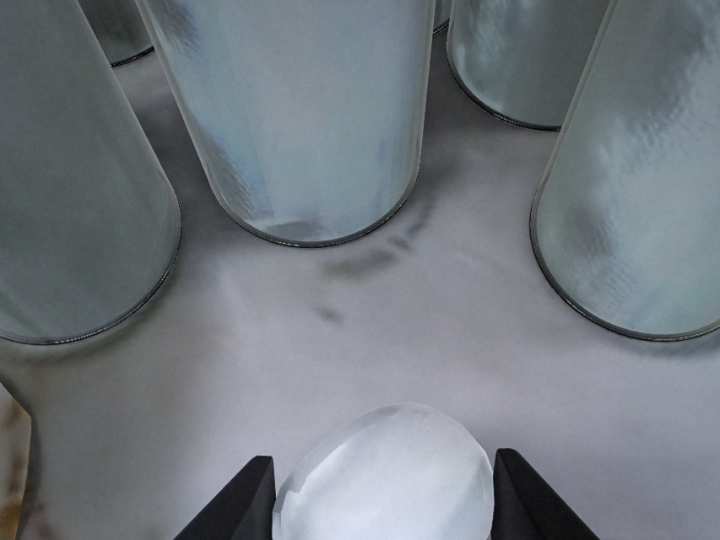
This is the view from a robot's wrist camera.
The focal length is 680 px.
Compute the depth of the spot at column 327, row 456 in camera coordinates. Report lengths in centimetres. 10.7 centimetres
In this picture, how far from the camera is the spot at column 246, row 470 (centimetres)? 10.3 centimetres
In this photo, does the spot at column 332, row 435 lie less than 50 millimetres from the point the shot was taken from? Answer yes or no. no
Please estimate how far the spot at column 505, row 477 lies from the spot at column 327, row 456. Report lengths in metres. 0.028 metres
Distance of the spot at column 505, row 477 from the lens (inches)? 3.9 inches
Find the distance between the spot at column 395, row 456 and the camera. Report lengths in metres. 0.102 metres
